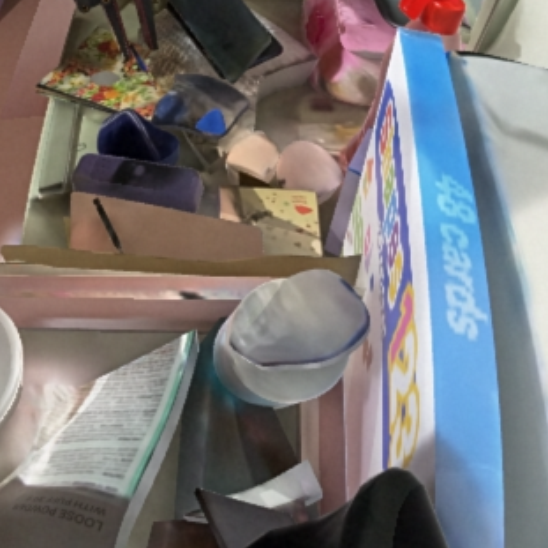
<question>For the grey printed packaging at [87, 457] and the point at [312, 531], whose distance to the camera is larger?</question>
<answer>The grey printed packaging at [87, 457]</answer>
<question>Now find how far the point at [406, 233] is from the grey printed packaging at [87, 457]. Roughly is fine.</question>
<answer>17 cm</answer>
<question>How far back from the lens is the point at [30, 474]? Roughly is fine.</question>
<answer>23 cm</answer>
